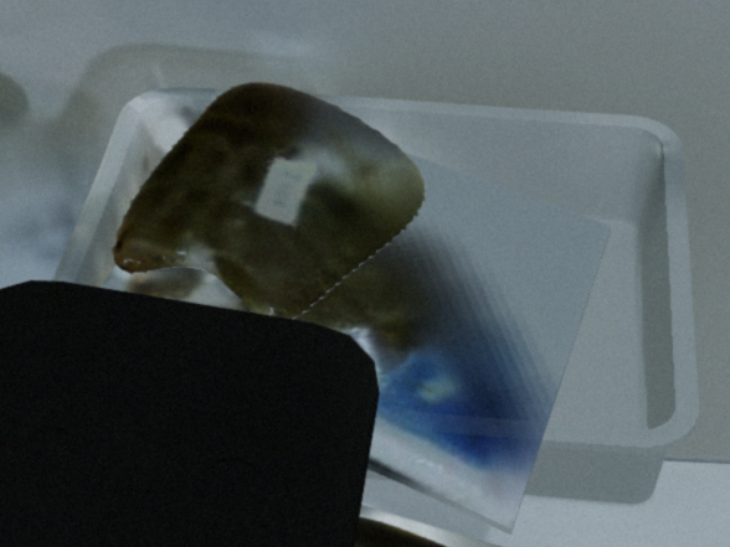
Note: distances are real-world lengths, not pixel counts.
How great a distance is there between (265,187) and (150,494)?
0.27 meters

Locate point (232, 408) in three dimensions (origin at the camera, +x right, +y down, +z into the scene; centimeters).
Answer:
(-1.4, 1.5, 15.7)

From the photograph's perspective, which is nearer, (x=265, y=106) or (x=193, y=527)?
(x=193, y=527)

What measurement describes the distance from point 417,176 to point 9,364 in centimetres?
28.0

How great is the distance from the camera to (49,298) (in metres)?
0.17

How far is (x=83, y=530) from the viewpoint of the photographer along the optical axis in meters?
0.14

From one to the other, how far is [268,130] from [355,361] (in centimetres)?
27.3

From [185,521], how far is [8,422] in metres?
0.02

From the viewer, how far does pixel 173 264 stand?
40.0 centimetres

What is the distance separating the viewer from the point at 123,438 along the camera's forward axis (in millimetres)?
153

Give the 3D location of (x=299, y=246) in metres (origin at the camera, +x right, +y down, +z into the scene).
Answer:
(-0.018, -0.008, 0.403)

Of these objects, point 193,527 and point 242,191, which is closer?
point 193,527

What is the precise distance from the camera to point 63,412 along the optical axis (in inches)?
6.08

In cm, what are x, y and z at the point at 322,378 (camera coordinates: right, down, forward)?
(-0.5, 1.2, 16.2)

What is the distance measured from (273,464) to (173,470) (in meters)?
0.01

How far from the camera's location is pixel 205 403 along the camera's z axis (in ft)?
0.52

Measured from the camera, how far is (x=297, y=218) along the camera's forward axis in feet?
1.34

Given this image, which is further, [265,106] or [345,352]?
[265,106]

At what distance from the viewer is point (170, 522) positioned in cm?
14.6

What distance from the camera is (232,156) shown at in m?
0.42

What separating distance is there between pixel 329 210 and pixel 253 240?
25 millimetres
